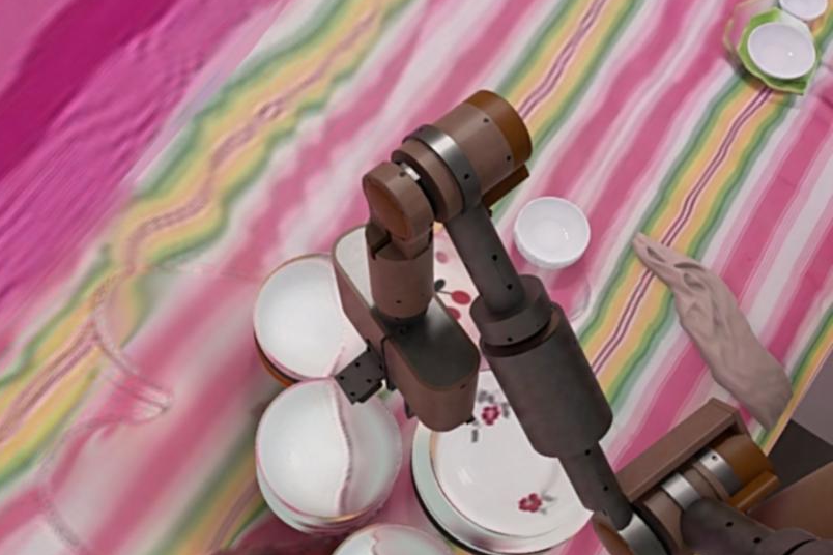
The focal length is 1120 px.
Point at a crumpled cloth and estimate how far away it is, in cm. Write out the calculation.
Location: (718, 305)
Endpoints: (660, 243), (778, 418)
Span in pixels = √((778 - 660)² + (418 - 243)²) = 211 px
Actual span ≈ 21.5 cm
Depth = focal length × actual span / span in pixels = 1120 × 21.5 / 211 = 114.1 cm
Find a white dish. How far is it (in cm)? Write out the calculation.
Location: (790, 61)
Endpoints: (748, 50), (815, 50)
Span in pixels = 815 - 748 = 67 px
Actual span ≈ 7.7 cm
Depth = focal length × actual span / span in pixels = 1120 × 7.7 / 67 = 128.7 cm
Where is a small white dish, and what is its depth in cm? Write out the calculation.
Location: (568, 235)
Endpoints: (515, 229), (589, 229)
Span in pixels = 589 - 515 = 74 px
Actual span ≈ 7.8 cm
Depth = focal length × actual span / span in pixels = 1120 × 7.8 / 74 = 118.1 cm
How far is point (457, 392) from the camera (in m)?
0.763
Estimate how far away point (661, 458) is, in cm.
79.3
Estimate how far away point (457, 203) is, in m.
0.666
